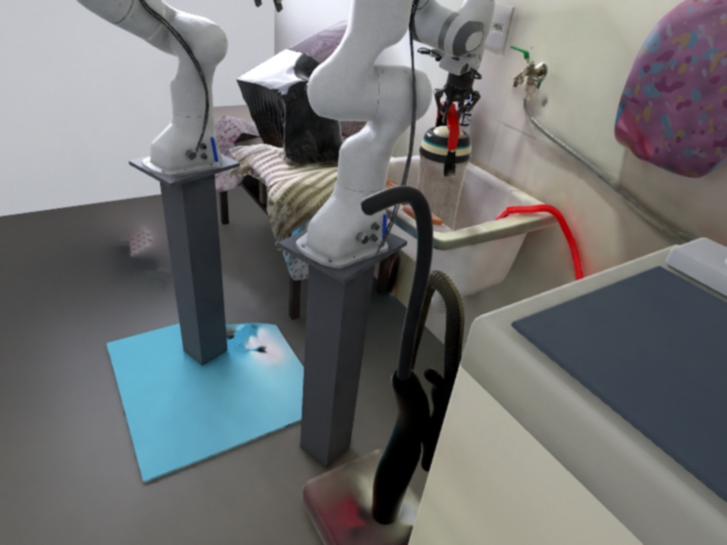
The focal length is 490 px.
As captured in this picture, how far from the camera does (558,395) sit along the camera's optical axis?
25.40 inches

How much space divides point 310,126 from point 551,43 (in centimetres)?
79.4

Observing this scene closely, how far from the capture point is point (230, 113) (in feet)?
7.626

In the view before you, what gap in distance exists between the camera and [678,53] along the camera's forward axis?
0.980m

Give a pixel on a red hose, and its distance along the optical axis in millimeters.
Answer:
(561, 219), 1378 millimeters

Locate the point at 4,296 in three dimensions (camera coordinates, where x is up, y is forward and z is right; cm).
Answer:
(-9.8, 201.7, -146.5)

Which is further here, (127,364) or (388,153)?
(127,364)

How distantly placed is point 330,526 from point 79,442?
32.37 inches

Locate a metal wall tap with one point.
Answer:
(526,71)

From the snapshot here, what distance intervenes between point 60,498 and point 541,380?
1361 millimetres

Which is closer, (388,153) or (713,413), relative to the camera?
(713,413)

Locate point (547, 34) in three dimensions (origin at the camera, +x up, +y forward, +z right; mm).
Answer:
(642, 1333, 496)

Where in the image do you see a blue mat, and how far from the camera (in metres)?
[257, 379], 1.770 metres

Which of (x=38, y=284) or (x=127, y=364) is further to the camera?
(x=38, y=284)

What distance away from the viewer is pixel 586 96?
50.31 inches

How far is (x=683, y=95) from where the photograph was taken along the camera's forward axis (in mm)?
985

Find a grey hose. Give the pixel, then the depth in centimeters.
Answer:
(534,120), 139.3 centimeters

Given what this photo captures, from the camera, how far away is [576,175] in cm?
135.4

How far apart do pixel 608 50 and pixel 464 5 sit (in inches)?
14.46

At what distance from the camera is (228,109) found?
7.773 ft

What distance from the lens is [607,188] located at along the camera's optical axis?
128.5 cm
